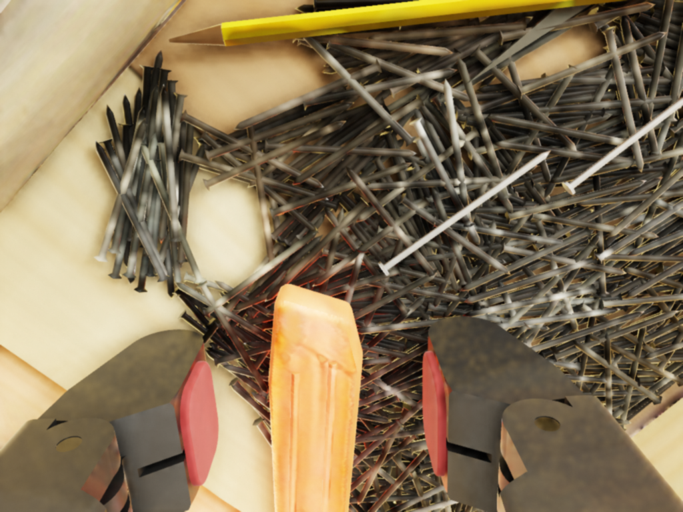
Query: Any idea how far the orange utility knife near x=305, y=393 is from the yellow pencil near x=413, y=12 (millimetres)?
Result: 124 mm
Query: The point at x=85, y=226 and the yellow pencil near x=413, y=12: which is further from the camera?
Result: the point at x=85, y=226
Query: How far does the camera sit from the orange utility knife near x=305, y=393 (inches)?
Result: 7.3 in
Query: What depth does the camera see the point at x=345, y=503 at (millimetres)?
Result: 206 mm
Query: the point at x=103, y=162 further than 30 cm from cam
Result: no
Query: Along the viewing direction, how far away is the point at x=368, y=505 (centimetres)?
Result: 22.9 cm
